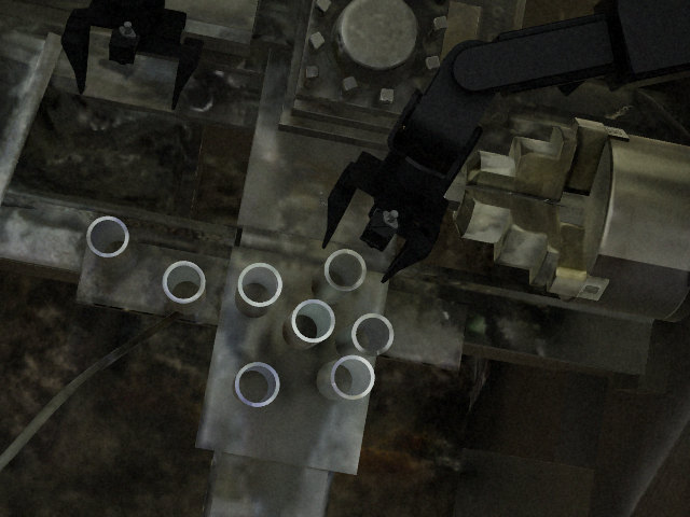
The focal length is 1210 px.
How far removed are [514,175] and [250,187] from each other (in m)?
0.32

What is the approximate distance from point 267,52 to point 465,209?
1.139 feet

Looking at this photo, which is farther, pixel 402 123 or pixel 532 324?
pixel 532 324

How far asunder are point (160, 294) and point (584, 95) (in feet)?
2.10

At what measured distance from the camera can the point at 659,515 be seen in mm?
1487

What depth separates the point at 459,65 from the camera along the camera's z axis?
111.0cm

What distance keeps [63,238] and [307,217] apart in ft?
0.99

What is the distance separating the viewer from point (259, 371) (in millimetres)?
1373

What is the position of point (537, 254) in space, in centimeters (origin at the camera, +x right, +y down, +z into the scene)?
(21.1, -0.4, 133.0)

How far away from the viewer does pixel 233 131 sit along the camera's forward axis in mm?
1626

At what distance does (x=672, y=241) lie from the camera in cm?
129.2

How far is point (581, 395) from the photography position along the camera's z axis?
1.77 metres

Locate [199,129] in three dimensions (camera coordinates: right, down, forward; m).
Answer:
(-0.188, -0.167, 1.574)

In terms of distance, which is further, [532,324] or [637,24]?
[532,324]

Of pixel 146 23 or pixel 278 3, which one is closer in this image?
pixel 146 23

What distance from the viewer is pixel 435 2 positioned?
1.35 metres

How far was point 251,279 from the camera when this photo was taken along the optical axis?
136.9 centimetres

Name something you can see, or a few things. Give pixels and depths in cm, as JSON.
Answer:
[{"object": "tube", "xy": [336, 260], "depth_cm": 131.6}]
